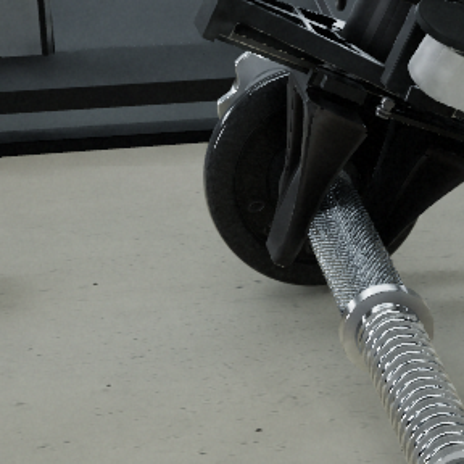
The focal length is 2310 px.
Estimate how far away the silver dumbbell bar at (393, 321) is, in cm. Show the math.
Physical size ≈ 3.3 cm
Edge pixels: (341, 343), (428, 308)
Size in pixels = √((428 - 341)² + (343 - 308)²) = 94 px
Depth = focal length × physical size / size in pixels = 2310 × 3.3 / 94 = 81.1 cm
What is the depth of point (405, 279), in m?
0.973
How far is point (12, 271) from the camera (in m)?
1.002
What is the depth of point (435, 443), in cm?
73.3
